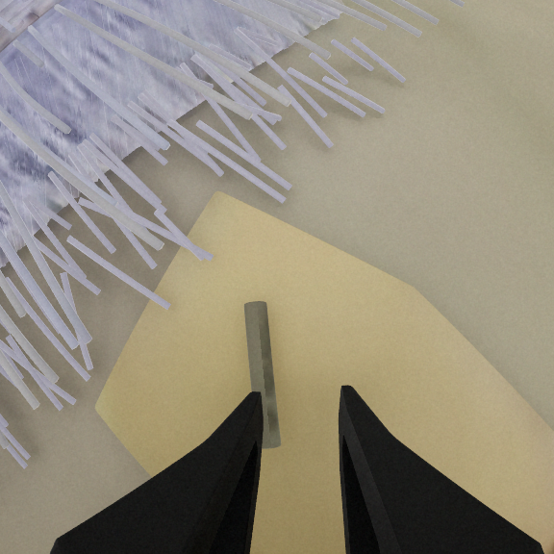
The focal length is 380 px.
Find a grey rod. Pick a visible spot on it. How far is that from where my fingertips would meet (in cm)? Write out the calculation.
Where the fingertips would meet: at (300, 404), depth ≈ 11.0 cm
Grey rod: at (265, 385), depth ≈ 12.1 cm
Forward = object depth - fingertip depth = 12.1 - 11.0 = 1.1 cm
Right of the fingertips ≈ -1.1 cm
Down from the fingertips ≈ -0.3 cm
Straight-line distance = √(forward² + right² + down²) = √(1.1² + (-1.1)² + (-0.3)²) = 1.6 cm
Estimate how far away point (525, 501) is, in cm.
11.4
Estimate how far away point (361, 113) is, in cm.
15.1
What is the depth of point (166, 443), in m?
0.123
